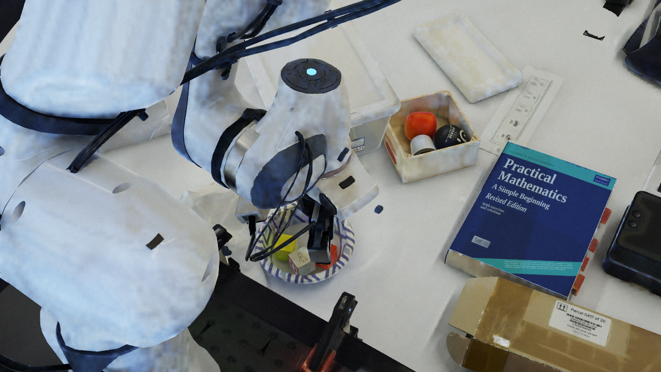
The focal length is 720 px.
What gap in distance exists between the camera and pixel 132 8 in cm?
43.9

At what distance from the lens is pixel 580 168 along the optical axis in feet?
3.800

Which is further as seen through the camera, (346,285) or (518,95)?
(518,95)

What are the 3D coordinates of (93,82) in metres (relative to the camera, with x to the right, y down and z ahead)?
(-0.148, -0.064, 0.449)

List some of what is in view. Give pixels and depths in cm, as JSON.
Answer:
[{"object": "blue textbook", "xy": [529, 202], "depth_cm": 112.0}, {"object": "dark bag", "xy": [650, 70], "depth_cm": 131.8}, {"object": "off-white rectangular slab", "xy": [473, 80], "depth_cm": 132.8}]

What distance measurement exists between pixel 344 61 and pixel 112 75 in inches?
32.06

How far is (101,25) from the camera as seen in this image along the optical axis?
0.438 metres

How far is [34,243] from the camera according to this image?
0.460 metres

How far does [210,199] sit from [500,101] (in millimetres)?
559

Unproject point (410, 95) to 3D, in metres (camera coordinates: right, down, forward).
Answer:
(0.149, -0.167, 1.339)

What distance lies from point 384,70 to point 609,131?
423 millimetres

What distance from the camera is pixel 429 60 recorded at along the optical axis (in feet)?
4.585

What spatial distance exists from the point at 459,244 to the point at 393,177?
194 mm

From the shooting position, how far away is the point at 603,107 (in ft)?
4.263

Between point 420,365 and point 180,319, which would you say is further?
point 420,365

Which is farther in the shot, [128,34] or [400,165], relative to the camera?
[400,165]

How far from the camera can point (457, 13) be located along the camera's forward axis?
1.439 meters

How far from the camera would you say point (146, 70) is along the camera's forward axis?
459mm
